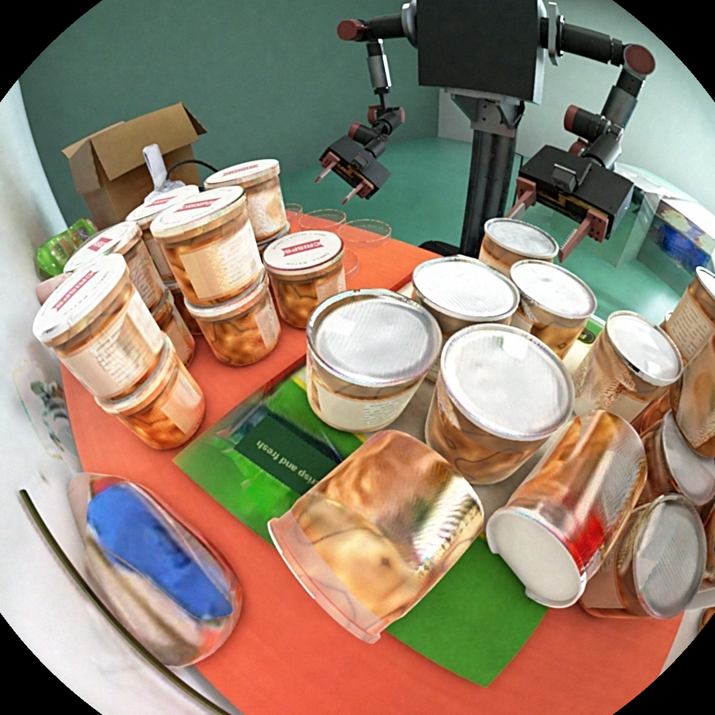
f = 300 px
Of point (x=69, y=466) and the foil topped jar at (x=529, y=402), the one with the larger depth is point (x=69, y=466).
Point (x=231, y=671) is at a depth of 11.9cm.
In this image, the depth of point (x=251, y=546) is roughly 19.0cm.
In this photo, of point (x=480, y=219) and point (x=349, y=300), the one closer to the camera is point (x=349, y=300).
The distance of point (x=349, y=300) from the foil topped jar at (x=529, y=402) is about 13.1cm.
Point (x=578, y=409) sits 21.2cm from the camera.
